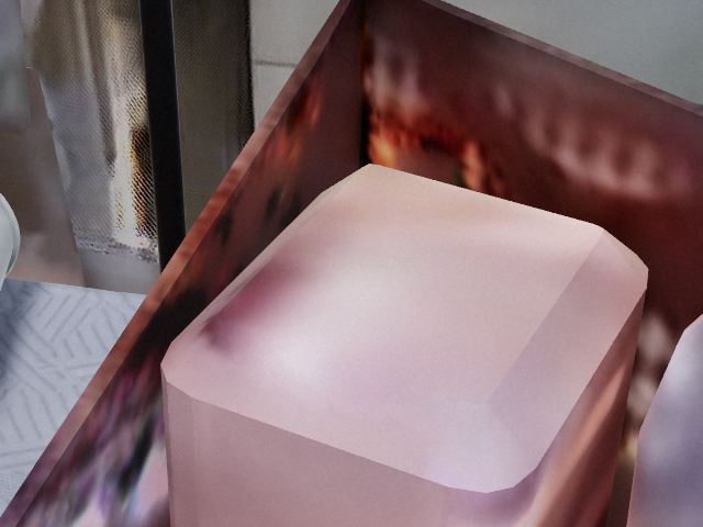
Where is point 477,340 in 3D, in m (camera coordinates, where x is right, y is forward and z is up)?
(0.027, 0.315, -0.016)

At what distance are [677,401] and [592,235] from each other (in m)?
0.059

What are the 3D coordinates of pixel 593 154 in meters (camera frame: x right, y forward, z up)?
(0.060, 0.369, 0.027)

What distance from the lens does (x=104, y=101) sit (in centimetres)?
117.7

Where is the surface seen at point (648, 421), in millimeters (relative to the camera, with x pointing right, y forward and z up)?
(63, 317, -34)

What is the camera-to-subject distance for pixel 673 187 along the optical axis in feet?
1.168

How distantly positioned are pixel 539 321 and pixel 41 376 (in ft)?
0.787

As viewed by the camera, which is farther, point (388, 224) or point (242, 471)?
point (388, 224)

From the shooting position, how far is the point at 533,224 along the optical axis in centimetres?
35.1

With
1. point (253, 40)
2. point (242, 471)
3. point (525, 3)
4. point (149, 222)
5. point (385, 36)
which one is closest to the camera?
point (242, 471)

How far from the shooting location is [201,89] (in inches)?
45.13

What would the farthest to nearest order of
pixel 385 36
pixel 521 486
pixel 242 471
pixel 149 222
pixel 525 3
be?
pixel 149 222, pixel 525 3, pixel 385 36, pixel 242 471, pixel 521 486

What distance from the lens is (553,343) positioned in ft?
1.052

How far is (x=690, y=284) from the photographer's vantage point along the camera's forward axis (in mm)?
365

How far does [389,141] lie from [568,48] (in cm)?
65.3

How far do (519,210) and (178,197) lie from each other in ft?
1.966

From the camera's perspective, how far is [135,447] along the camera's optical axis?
0.334 metres

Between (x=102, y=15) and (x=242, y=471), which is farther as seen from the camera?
(x=102, y=15)

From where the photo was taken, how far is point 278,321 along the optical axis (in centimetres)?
31.9

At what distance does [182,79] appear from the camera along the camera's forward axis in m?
1.146

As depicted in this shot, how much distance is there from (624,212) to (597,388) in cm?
5.6

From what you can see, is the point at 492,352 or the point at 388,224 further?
the point at 388,224

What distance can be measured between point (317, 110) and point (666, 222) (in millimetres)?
94
